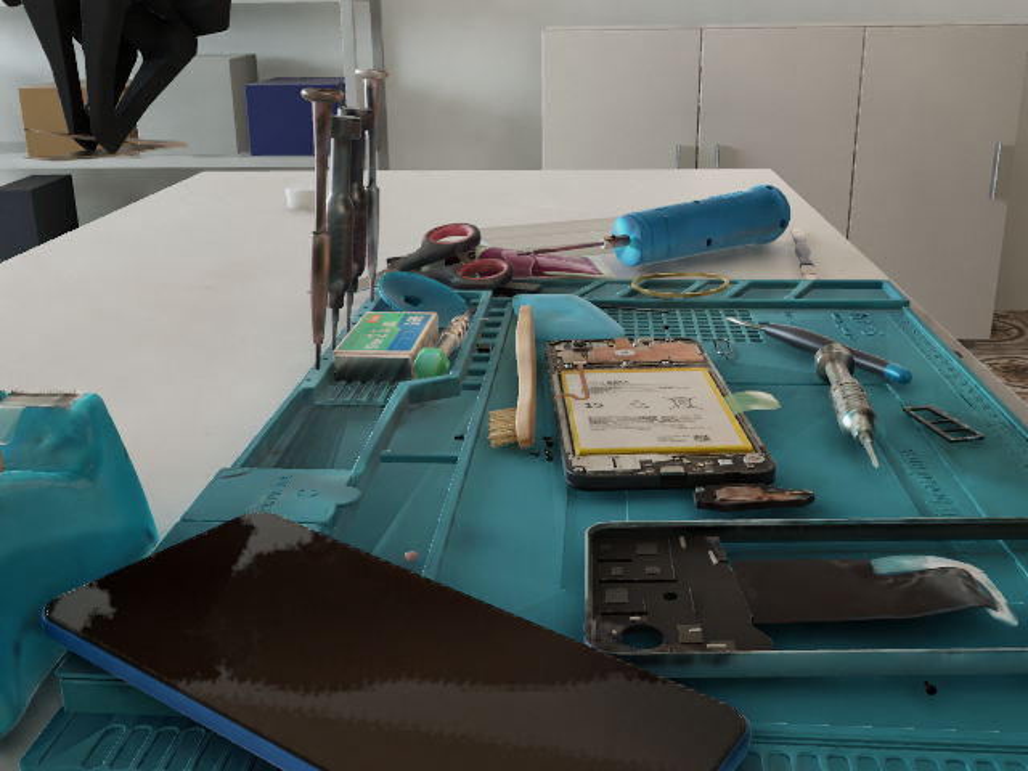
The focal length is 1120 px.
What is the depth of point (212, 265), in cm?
75.1
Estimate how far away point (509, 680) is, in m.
0.261
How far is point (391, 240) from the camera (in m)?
0.824
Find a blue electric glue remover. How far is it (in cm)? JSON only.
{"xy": [736, 217], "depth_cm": 74.3}
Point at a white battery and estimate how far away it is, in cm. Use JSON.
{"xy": [660, 403], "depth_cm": 44.9}
